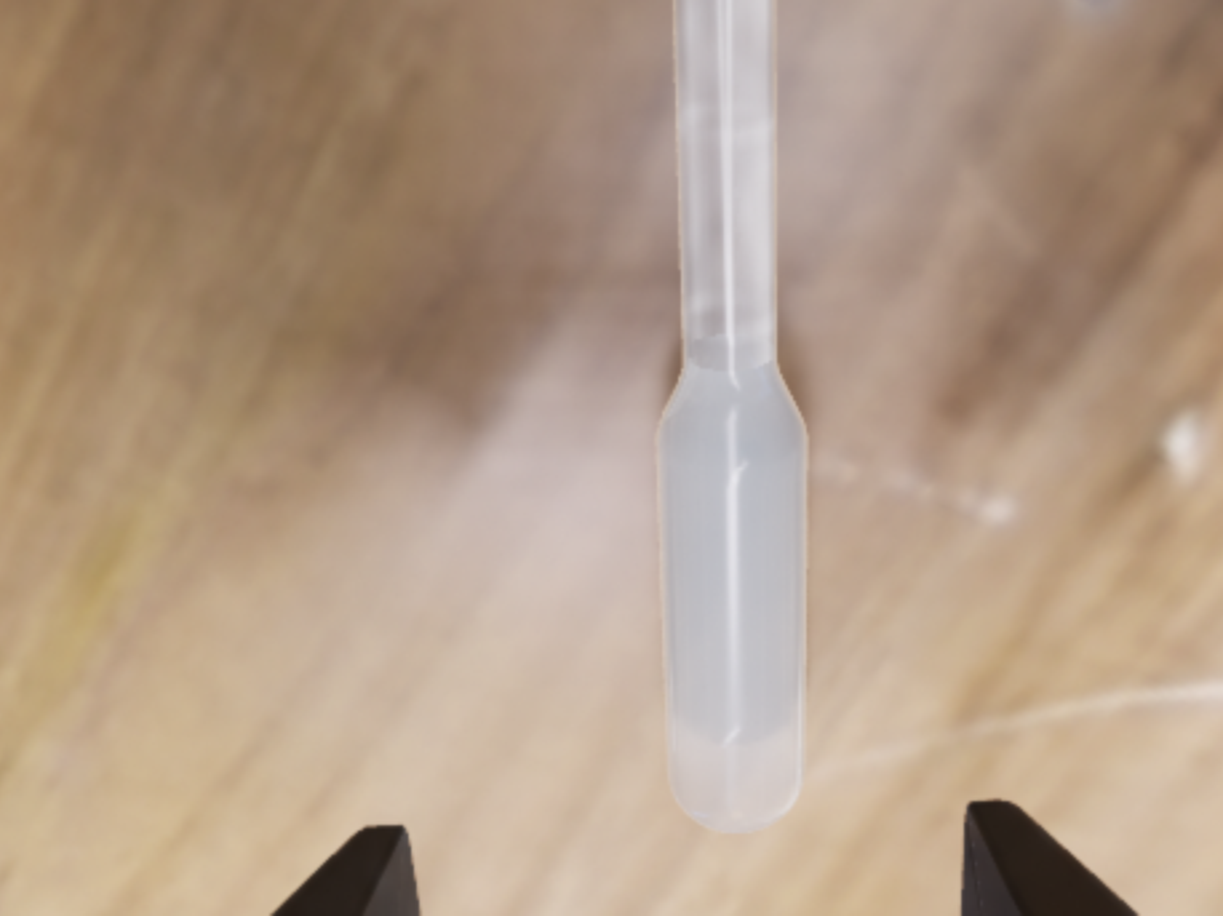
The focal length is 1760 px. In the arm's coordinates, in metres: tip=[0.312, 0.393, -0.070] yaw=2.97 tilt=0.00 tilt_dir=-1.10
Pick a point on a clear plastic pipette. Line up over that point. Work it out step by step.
Clear plastic pipette: at (714, 684)
Where the gripper would land: (685, 637)
Offset right in the picture ≈ 0.003 m
Offset up in the picture ≈ -0.004 m
Picture right, in the arm's axes = (cos(yaw), sin(yaw)) = (cos(2.97), sin(2.97)) = (-0.985, 0.171)
Picture up, in the arm's axes = (-sin(yaw), cos(yaw)) = (-0.171, -0.985)
Move = offset right * picture right + offset up * picture up = 0.003 * (-0.985, 0.171) + (-0.004) * (-0.171, -0.985) = (-0.002, 0.004) m
New position = tip + move = (0.312, 0.393) + (-0.002, 0.004) = (0.310, 0.397) m
Length of the move = sqrt((-0.002)^2 + 0.004^2) = 0.004 m
Lined up to begin with (within 0.02 m)? 0.004 < 0.02, so yes
